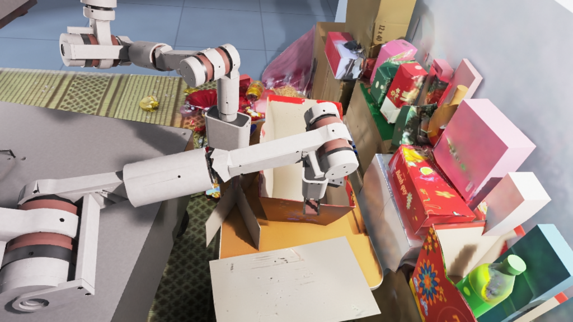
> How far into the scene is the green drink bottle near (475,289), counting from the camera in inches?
25.6 inches.
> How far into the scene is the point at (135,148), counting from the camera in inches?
36.2 inches.
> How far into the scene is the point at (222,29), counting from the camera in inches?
87.2 inches.
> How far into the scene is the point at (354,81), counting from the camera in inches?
54.0 inches.
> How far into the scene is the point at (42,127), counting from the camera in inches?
36.8 inches.
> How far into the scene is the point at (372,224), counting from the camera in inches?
38.1 inches.
